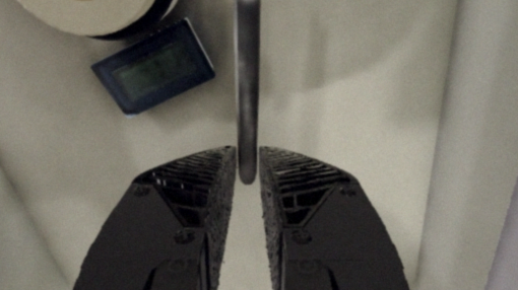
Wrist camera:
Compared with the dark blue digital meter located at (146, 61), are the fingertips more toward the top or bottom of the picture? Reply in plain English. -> The fingertips are nearer the bottom of the picture than the dark blue digital meter located at (146, 61).
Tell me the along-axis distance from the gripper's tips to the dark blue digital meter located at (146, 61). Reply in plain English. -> 1.6 cm along the approach axis.
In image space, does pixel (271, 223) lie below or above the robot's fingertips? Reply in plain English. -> Pixel (271, 223) appears below the robot's fingertips in the photo.
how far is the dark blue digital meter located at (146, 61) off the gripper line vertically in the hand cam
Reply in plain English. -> You need 4.1 cm up.
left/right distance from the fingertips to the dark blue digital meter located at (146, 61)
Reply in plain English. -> It's 4.7 cm to the left.
